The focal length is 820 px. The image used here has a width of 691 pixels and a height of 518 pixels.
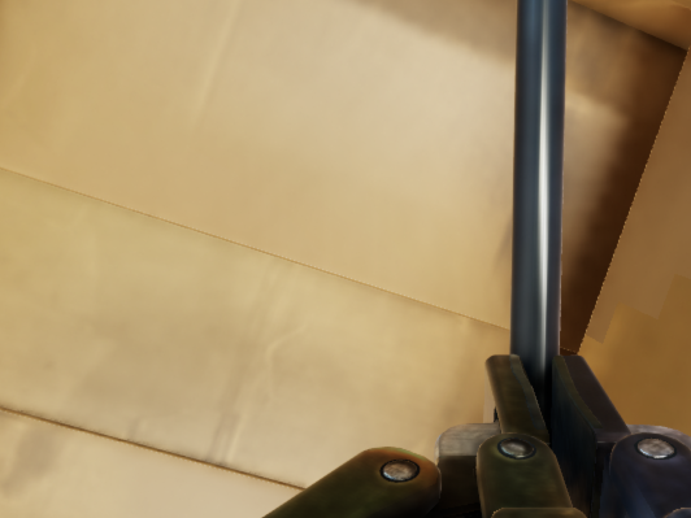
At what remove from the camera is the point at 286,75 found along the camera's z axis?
40.4 centimetres

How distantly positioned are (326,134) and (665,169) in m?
0.162

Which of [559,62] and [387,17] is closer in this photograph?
[559,62]

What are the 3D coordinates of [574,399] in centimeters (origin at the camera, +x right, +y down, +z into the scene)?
(4.0, 2.5, 14.2)

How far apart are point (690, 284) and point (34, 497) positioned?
32.9 cm

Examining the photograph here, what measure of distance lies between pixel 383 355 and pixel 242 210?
10.5 centimetres

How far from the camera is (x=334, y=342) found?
1.398ft

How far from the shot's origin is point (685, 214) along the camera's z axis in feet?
1.024

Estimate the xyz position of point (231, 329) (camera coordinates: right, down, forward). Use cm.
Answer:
(-5.8, 3.6, 42.1)

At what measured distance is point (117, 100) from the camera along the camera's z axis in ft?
1.309

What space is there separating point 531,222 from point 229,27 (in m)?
0.276

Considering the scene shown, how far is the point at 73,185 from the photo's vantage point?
0.402m

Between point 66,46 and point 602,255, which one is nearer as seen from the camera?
point 66,46

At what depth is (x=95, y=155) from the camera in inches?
15.79

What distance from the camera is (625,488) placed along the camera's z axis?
115mm

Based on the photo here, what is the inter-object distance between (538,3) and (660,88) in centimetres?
29.2

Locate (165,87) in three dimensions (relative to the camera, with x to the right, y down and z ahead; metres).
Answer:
(-0.086, -0.082, 0.400)

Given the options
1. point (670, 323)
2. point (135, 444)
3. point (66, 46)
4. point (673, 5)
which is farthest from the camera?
point (135, 444)

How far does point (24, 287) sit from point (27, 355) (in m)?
0.034

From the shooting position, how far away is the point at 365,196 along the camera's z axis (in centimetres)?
41.4

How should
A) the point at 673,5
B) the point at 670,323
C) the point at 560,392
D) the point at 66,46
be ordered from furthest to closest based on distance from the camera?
the point at 66,46 → the point at 673,5 → the point at 670,323 → the point at 560,392

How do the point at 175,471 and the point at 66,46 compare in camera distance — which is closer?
the point at 66,46

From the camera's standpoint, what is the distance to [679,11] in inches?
14.45
